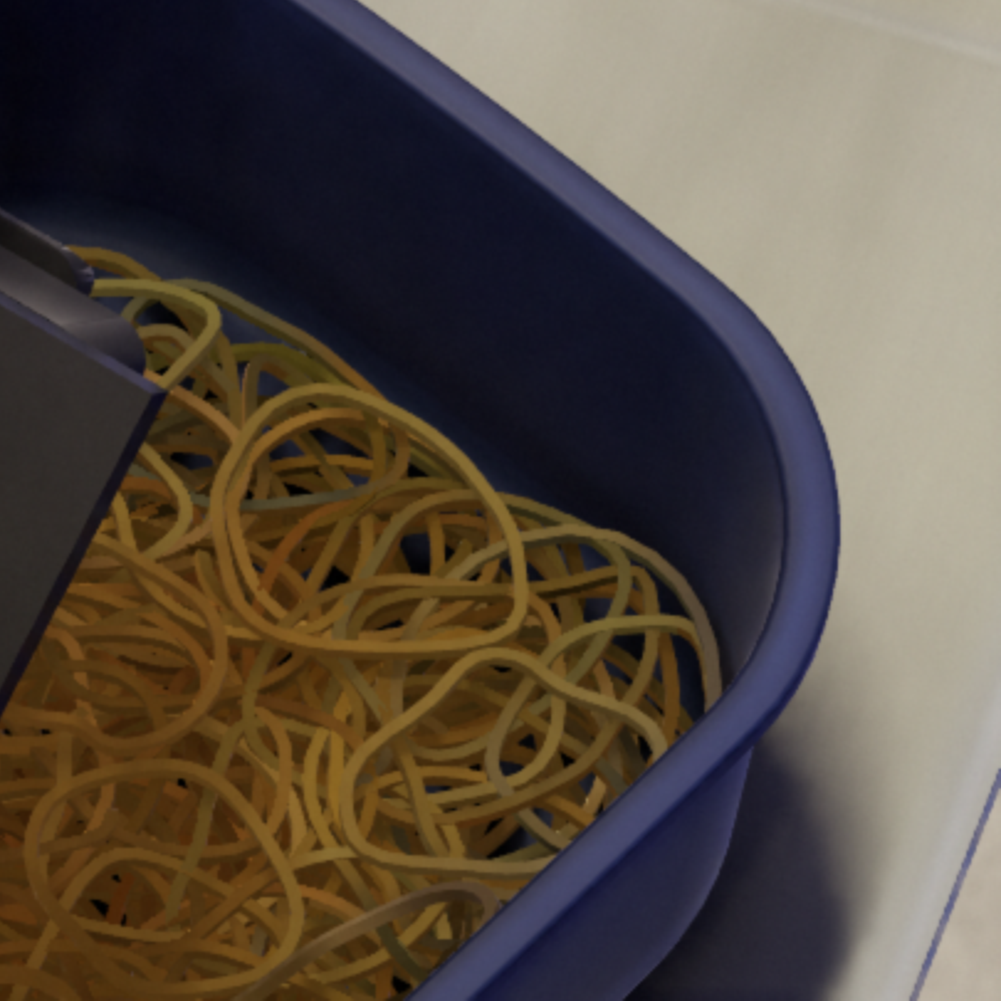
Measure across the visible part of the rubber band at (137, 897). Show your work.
Real span ≈ 2.9 cm
Opposite edges: (76, 946), (252, 808)
Span in the image = √((252 - 76)² + (946 - 808)²) = 224 px
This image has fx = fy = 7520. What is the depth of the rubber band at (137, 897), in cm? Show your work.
Distance = focal length · real span / span in the image = 7520 · 2.9 / 224 = 97.4 cm
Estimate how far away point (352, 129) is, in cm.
97.9
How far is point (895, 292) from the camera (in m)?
1.03
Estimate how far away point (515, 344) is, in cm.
98.1
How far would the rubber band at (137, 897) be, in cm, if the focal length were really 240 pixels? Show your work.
Distance = focal length · real span / span in the image = 240 · 2.9 / 224 = 3.1 cm
